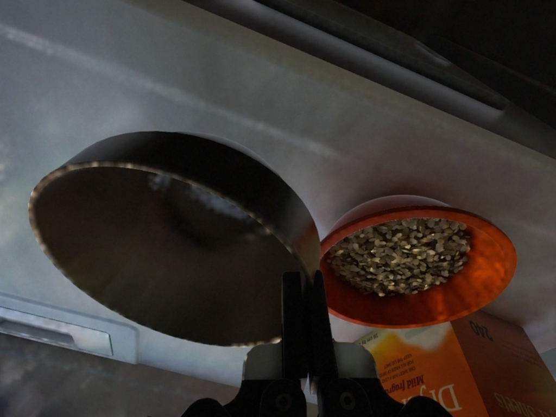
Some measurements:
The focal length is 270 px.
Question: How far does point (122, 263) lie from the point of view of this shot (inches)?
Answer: 5.9 in

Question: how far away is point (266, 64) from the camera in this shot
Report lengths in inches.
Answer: 5.3 in

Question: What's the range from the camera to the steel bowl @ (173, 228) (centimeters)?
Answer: 17.2 cm

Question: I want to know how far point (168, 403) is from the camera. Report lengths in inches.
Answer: 17.3 in

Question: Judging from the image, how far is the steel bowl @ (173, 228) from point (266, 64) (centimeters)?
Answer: 10.9 cm

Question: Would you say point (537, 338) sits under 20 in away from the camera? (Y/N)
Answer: Y

